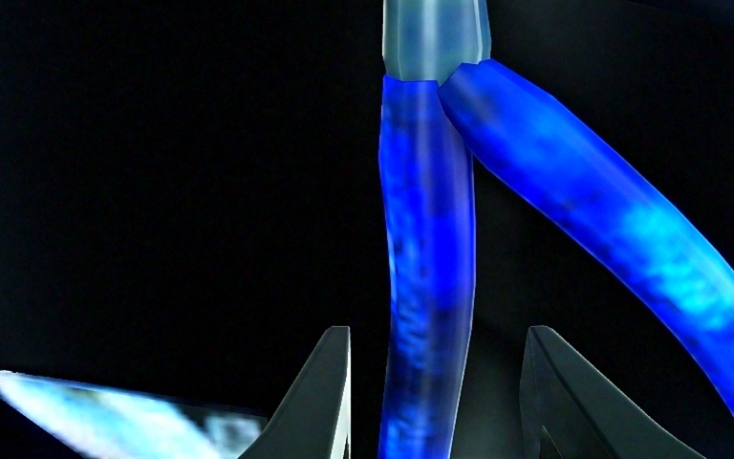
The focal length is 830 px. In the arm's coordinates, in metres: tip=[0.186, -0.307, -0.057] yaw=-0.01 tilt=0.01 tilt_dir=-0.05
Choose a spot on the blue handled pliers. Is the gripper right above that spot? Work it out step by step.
Blue handled pliers: pixel (424, 108)
Where the gripper would land: (433, 332)
Offset right in the image ≈ -0.003 m
Offset up in the image ≈ 0.037 m
Image right, in the arm's axes = (cos(yaw), sin(yaw)) = (cos(-0.01), sin(-0.01)) = (1.000, -0.010)
Image up, in the arm's axes = (-sin(yaw), cos(yaw)) = (0.010, 1.000)
Move = offset right · image right + offset up · image up = -0.003 · (1.000, -0.010) + 0.037 · (0.010, 1.000) = (-0.003, 0.037) m
Target = tip + move = (0.186, -0.307) + (-0.003, 0.037) = (0.183, -0.270) m
Distance to move = √((-0.003)² + 0.037²) = 0.037 m
Lined up (within 0.02 m)? 0.037 ≥ 0.02, so no
